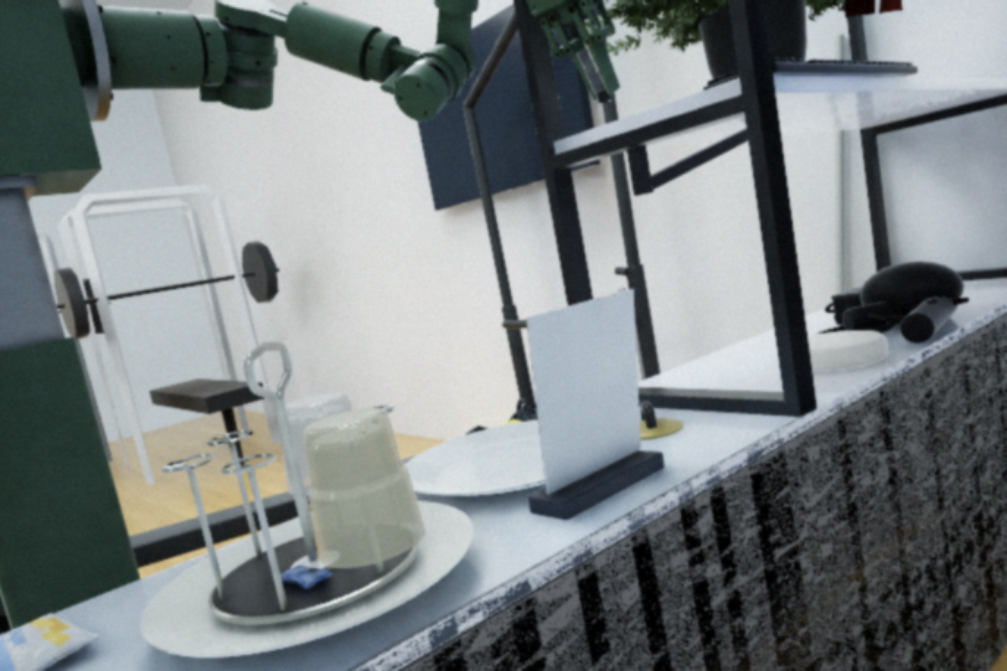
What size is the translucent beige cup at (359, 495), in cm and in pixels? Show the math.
Real size ≈ 12.0 cm
Opposite edges: (339, 412), (376, 562)
Size in the image = √((376 − 339)² + (562 − 412)²) = 154 px
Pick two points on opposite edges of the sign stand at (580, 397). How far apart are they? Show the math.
Real size ≈ 19.6 cm
Opposite edges: (564, 307), (600, 503)
Size in the image = √((600 − 564)² + (503 − 307)²) = 199 px
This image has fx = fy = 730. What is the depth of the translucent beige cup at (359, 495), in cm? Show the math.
Distance = focal length × real size ÷ size in the image = 730 × 12.0 ÷ 154 = 56.9 cm
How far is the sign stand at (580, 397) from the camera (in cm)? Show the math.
Distance = focal length × real size ÷ size in the image = 730 × 19.6 ÷ 199 = 71.9 cm
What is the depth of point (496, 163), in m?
2.76
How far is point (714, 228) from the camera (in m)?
2.18
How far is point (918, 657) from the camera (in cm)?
133.1
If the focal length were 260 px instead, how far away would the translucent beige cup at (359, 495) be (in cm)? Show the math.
Distance = focal length × real size ÷ size in the image = 260 × 12.0 ÷ 154 = 20.3 cm
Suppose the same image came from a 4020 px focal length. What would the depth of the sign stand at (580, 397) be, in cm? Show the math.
Distance = focal length × real size ÷ size in the image = 4020 × 19.6 ÷ 199 = 395.9 cm
